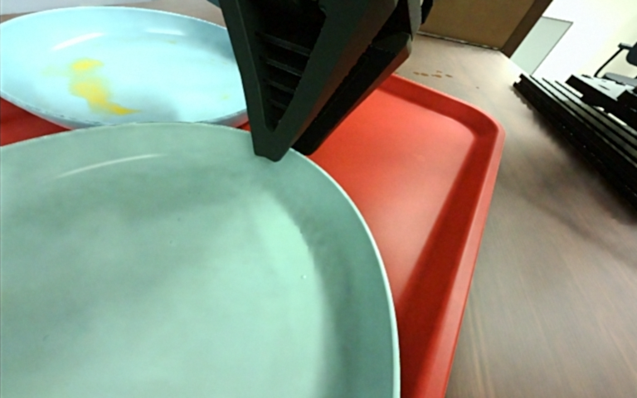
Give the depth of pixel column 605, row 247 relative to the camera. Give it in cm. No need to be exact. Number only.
14
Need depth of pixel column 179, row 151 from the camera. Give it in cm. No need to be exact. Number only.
13
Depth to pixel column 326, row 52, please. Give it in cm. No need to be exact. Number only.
7
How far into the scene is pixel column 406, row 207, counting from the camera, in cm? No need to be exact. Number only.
14
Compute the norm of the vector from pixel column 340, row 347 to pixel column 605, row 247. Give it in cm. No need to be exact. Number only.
19
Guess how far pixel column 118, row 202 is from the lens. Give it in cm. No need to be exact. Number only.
11
